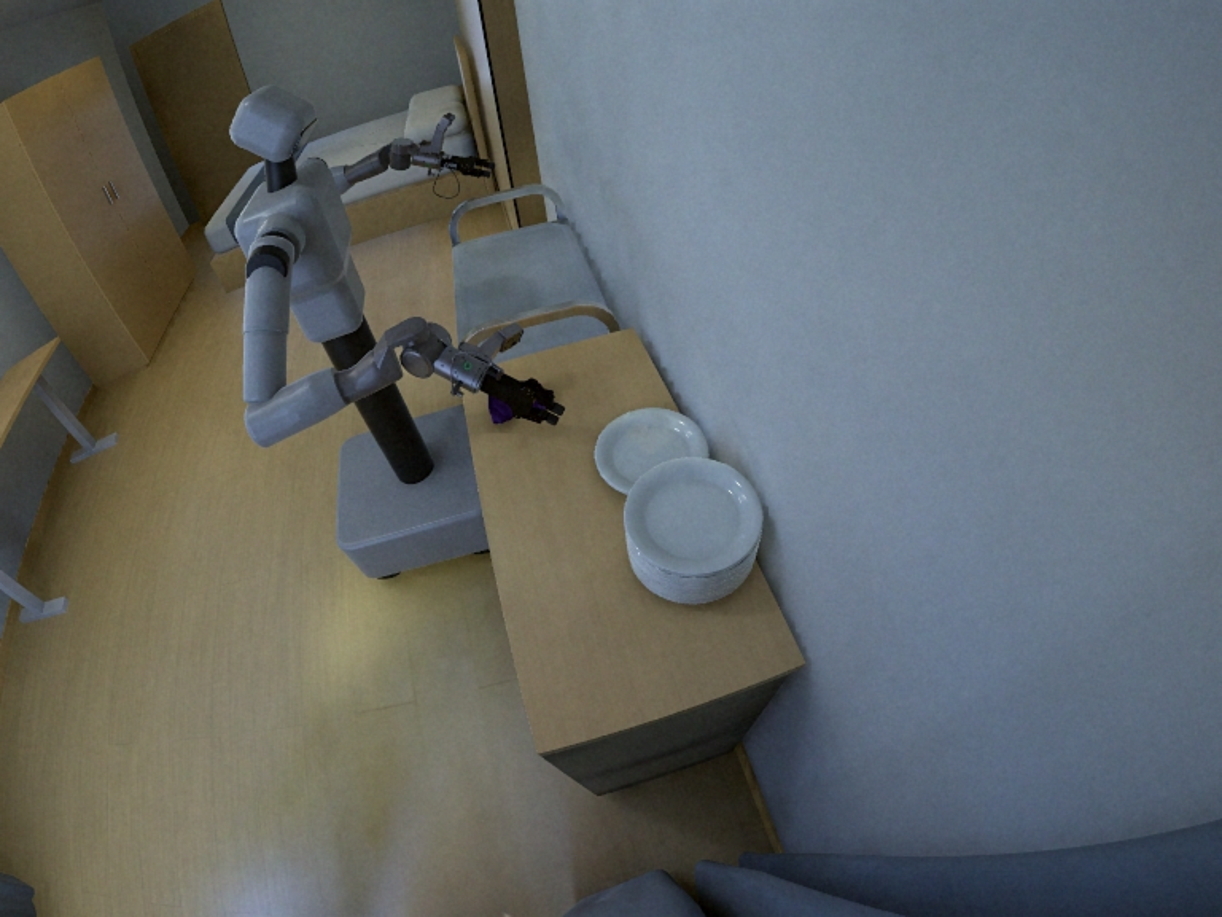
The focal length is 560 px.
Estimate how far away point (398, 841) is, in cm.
123.1
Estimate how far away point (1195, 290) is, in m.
0.146
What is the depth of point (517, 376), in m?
1.163
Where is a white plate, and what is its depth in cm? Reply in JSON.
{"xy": [677, 529], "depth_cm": 79.4}
